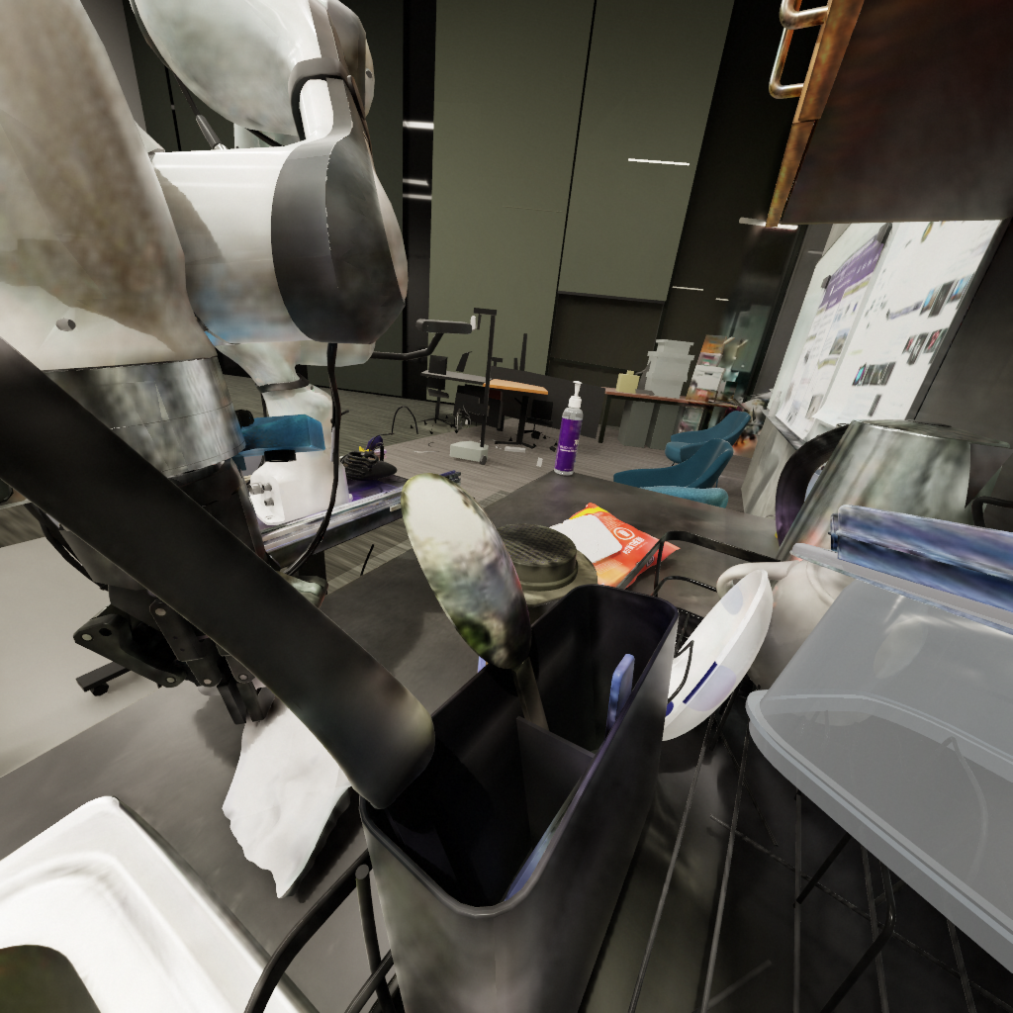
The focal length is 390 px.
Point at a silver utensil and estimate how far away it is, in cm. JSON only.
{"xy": [461, 580], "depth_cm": 13.7}
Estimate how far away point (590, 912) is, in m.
0.131
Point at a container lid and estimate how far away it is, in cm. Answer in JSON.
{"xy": [891, 551], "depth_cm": 14.8}
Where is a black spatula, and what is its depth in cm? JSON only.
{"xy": [382, 729], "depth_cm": 9.8}
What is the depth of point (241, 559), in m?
0.075
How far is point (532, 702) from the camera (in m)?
0.171
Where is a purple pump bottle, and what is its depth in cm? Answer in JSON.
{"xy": [570, 440], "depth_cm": 90.5}
